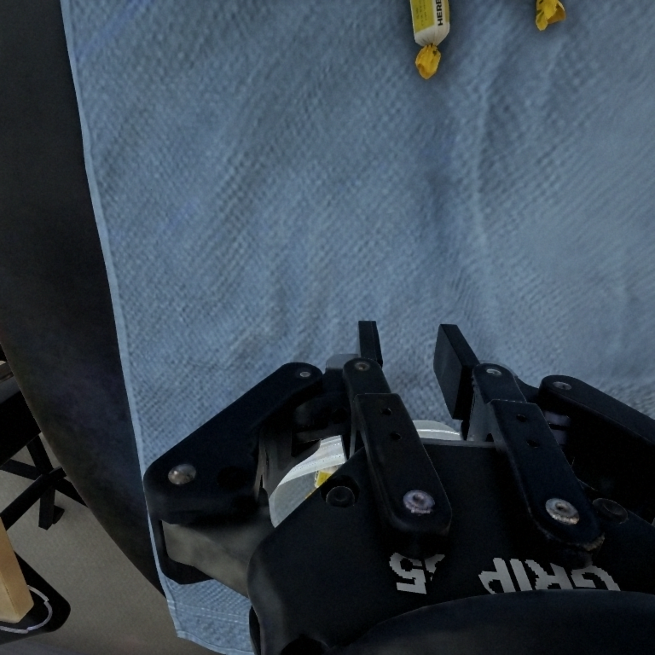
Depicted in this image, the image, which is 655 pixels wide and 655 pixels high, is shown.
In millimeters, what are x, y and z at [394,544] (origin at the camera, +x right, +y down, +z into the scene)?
(12, 38, 71)

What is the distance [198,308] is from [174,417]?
9.7 centimetres

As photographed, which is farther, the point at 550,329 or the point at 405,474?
the point at 550,329

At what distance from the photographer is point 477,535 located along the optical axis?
2.95 inches

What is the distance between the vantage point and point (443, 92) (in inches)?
7.91

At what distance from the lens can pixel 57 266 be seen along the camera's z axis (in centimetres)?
27.9

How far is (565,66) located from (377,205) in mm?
107

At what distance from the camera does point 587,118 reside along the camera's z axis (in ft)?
0.659

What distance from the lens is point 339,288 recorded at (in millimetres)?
255

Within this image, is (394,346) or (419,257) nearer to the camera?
(419,257)

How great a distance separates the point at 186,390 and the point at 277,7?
0.790ft

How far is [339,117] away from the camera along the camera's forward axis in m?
0.215

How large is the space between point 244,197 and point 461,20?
139mm

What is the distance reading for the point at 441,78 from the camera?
0.199 metres

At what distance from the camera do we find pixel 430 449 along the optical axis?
3.75 inches

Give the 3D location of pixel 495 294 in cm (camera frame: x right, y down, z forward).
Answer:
(9.9, -1.9, 24.0)

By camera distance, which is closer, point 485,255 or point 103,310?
point 485,255

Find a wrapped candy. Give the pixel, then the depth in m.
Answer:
(430, 15), 0.179 m
